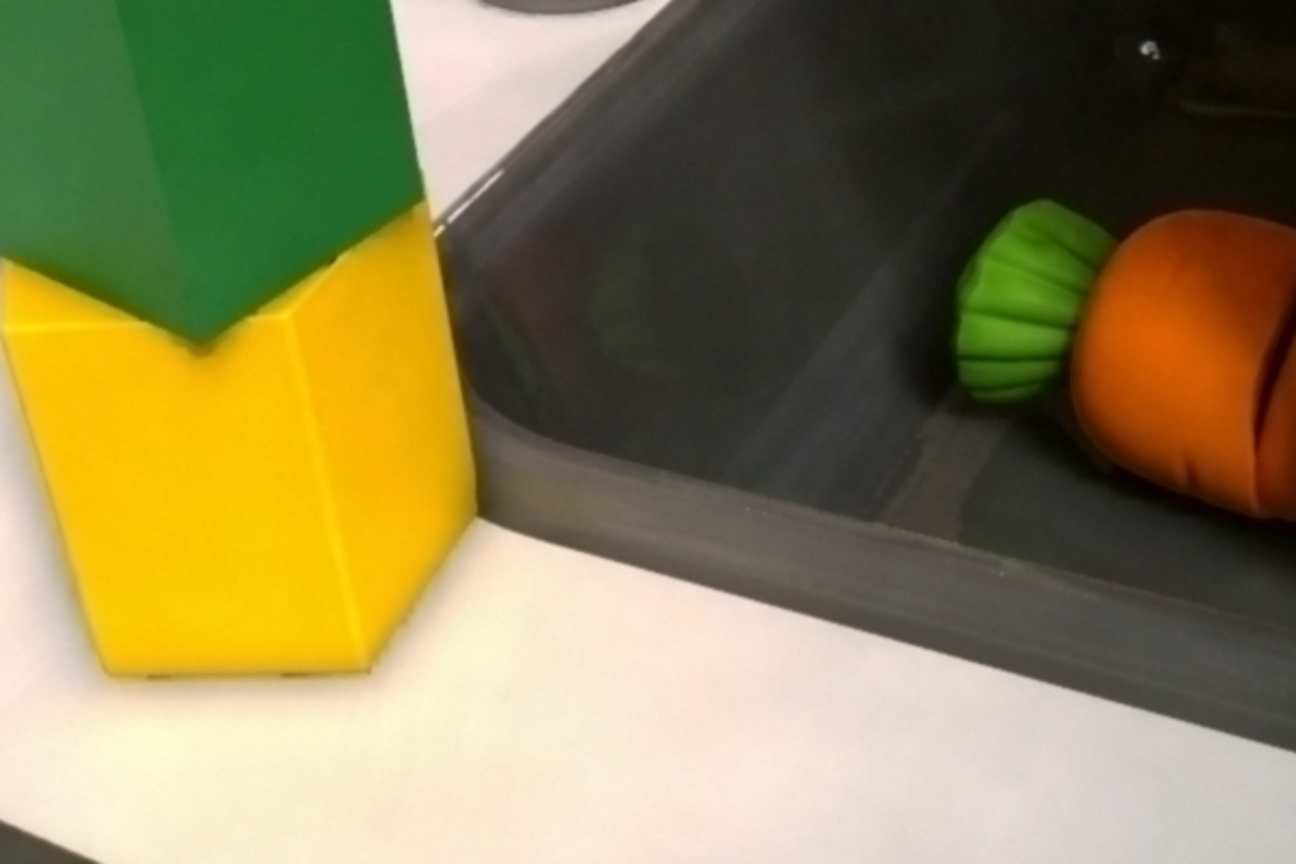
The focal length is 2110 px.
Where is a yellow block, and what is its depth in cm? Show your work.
Pixel: (244, 526)
Endpoints: (47, 493), (464, 404)
Apparent size = sqrt((464 - 47)^2 + (493 - 404)^2) = 426 px
True size: about 4.1 cm
Depth = focal length * true size / apparent size = 2110 * 4.1 / 426 = 20.3 cm
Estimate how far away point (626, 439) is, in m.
0.269
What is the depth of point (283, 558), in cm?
18.6
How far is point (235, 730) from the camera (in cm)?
18.9
